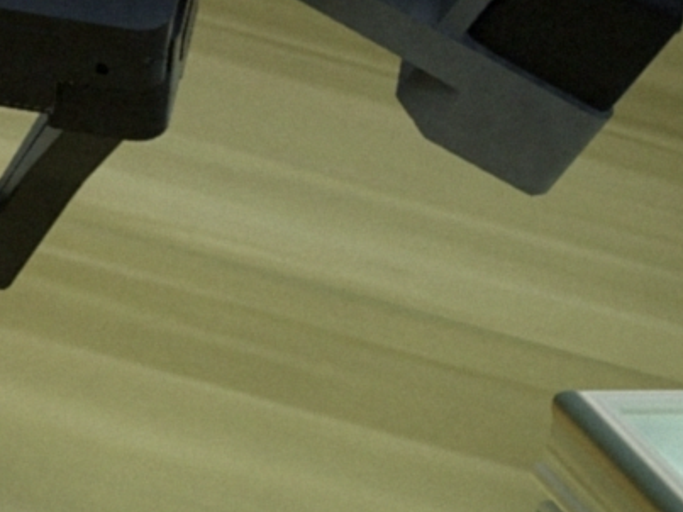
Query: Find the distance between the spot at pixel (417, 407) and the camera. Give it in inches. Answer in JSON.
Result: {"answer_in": 43.2}
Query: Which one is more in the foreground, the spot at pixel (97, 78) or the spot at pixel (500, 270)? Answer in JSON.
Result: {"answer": "spot at pixel (97, 78)"}
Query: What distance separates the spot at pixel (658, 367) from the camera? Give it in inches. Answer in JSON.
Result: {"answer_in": 44.9}
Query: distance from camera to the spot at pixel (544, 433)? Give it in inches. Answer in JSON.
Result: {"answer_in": 43.3}
